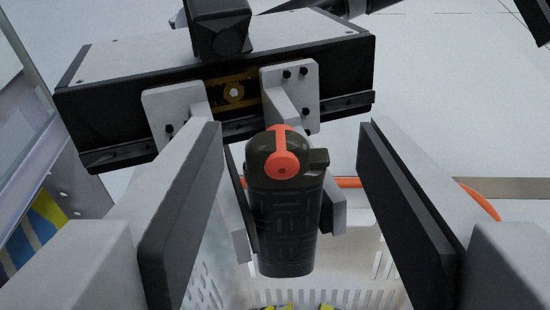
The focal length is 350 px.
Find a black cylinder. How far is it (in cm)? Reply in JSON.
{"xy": [286, 242], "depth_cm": 10.7}
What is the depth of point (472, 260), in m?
0.04
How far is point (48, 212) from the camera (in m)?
0.22
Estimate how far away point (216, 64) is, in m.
0.16
